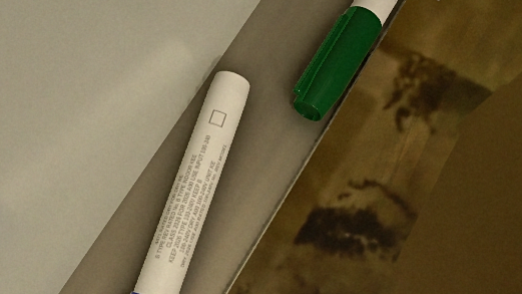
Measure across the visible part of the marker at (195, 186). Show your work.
True size ≈ 1.6 cm
Endpoints: (175, 179), (214, 193)
Size in the image = √((214 - 175)² + (193 - 179)²) = 41 px
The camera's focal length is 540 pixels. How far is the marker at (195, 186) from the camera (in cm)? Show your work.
Distance from the camera = focal length × true size / size in the image = 540 × 1.6 / 41 = 21.1 cm
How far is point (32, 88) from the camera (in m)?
0.115
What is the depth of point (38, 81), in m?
0.116
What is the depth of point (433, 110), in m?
1.122
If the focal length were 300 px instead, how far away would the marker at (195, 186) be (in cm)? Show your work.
Distance from the camera = focal length × true size / size in the image = 300 × 1.6 / 41 = 11.7 cm
